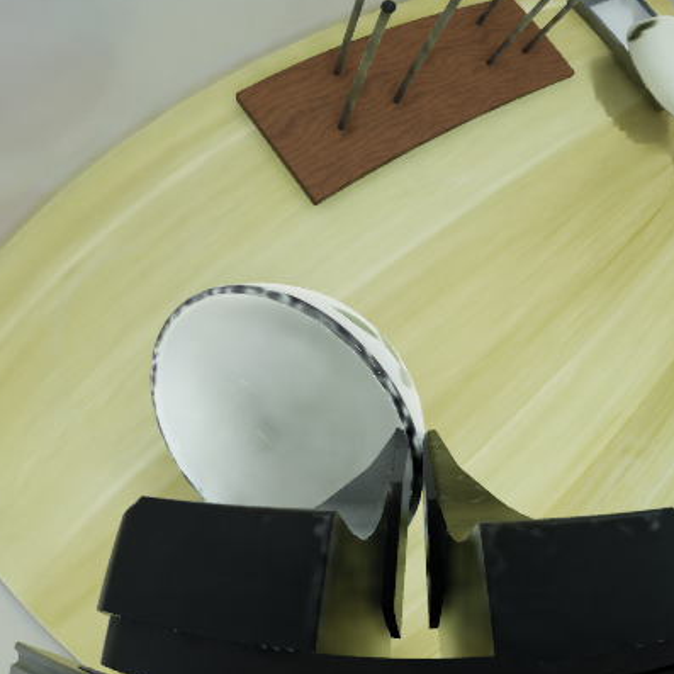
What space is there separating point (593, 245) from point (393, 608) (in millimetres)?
334

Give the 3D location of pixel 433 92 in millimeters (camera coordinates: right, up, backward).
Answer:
(64, 182, -282)

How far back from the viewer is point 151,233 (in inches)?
10.17

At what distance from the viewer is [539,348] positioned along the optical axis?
0.961ft

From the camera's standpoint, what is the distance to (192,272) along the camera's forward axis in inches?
10.27

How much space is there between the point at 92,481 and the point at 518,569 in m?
0.286

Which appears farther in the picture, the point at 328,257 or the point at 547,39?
the point at 547,39

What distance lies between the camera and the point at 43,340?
0.798 ft

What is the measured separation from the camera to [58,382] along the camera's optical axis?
0.799ft

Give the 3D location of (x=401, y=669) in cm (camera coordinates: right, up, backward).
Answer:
(0.4, -2.3, -2.4)

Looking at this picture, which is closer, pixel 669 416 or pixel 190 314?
pixel 190 314

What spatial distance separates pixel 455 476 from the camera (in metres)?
0.093

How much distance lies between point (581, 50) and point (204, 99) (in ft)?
1.172

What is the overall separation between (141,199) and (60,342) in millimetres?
104

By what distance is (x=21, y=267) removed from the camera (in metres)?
0.243

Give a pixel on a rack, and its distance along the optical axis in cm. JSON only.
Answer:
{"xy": [491, 68], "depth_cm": 29.1}

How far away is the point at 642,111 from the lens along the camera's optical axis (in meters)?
0.331
